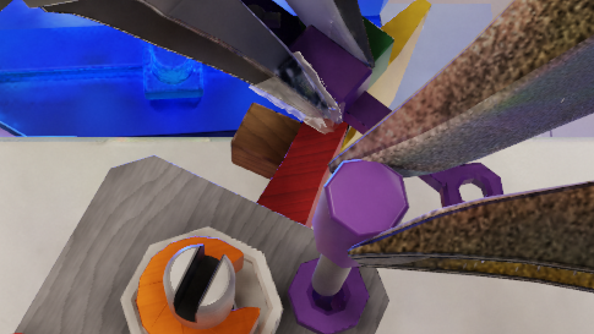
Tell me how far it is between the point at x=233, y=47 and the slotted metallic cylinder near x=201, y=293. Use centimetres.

roughly 7.4 cm

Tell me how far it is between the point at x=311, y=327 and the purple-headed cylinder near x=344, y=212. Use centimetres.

roughly 7.0 cm

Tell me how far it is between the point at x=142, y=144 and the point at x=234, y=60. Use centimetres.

roughly 18.5 cm

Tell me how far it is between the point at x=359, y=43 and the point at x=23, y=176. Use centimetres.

roughly 22.0 cm

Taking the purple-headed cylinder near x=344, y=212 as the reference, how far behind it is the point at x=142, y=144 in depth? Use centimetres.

Estimated 28.4 cm.

